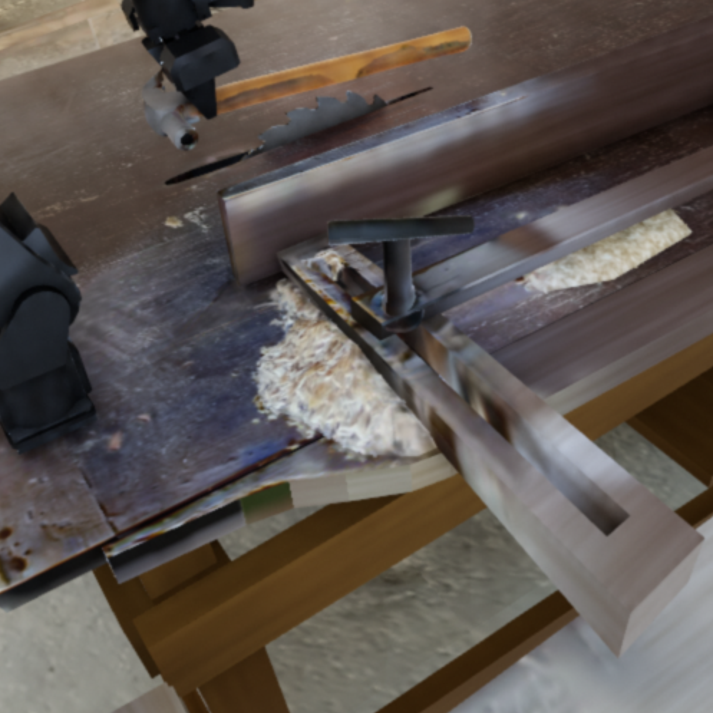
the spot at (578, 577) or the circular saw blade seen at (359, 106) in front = spot at (578, 577)
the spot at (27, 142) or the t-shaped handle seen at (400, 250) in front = t-shaped handle seen at (400, 250)
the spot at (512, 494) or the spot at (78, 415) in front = spot at (512, 494)
